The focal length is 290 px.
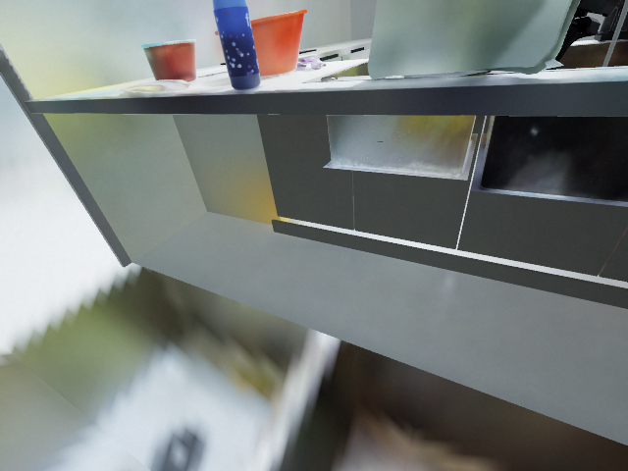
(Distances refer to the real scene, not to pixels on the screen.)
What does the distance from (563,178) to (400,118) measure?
0.997ft

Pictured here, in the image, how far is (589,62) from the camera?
2.125ft

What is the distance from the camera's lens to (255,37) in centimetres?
70.8

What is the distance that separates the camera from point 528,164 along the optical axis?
1.640ft

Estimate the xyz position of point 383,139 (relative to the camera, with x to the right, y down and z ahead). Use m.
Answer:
(0.154, -0.213, 0.641)

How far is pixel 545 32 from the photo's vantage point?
1.143ft

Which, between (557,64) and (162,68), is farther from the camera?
(162,68)

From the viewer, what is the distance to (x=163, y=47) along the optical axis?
2.674 feet

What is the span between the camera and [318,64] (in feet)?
2.675

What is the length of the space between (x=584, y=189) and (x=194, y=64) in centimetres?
104.4

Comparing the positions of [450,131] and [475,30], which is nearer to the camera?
[475,30]

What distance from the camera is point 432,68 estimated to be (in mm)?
450

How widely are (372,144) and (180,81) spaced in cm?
57.0

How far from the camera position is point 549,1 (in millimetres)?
338

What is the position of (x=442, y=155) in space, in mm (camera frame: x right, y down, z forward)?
(268, -167, 603)

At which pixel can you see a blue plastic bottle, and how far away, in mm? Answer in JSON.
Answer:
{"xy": [241, 28], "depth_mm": 546}

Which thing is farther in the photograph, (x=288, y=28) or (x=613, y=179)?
(x=288, y=28)

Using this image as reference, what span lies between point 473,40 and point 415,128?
201 millimetres
